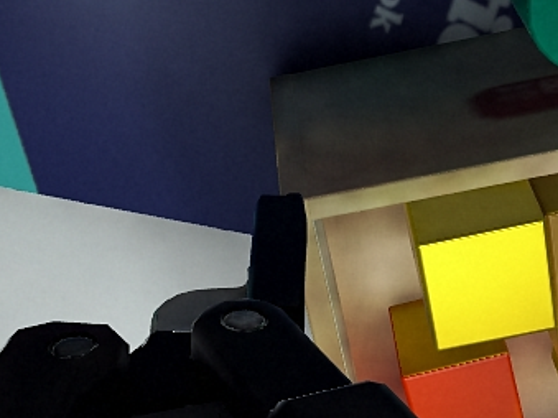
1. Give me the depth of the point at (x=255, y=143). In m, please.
roughly 0.277m
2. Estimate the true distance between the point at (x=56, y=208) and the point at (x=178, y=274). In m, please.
roughly 0.043m
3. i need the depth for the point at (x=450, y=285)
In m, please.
roughly 0.237m
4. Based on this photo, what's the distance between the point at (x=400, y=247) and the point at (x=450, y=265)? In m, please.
roughly 0.055m
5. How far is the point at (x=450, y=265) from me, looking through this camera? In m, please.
roughly 0.235m
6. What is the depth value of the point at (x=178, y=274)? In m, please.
roughly 0.345m
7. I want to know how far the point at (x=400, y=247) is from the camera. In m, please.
roughly 0.290m
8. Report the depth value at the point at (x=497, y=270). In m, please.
roughly 0.236m
